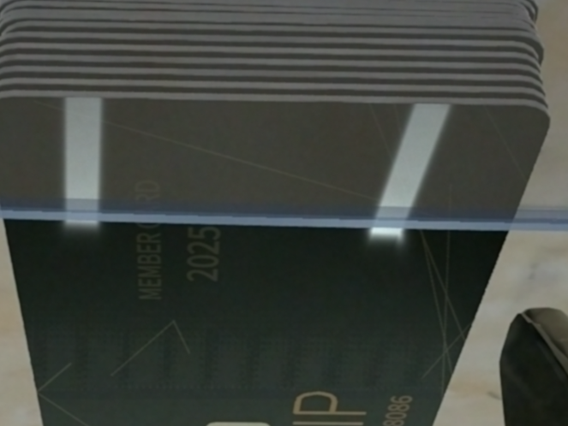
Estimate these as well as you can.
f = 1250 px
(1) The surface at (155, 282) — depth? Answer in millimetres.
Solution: 141mm.
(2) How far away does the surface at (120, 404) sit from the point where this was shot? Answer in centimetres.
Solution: 16.6cm.
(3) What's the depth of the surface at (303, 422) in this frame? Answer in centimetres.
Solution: 17.2cm.
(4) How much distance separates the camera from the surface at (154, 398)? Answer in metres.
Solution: 0.165m.
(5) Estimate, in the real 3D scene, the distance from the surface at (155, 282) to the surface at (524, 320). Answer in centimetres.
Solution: 4.2cm.
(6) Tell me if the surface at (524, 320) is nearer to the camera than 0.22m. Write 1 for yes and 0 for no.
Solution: 1
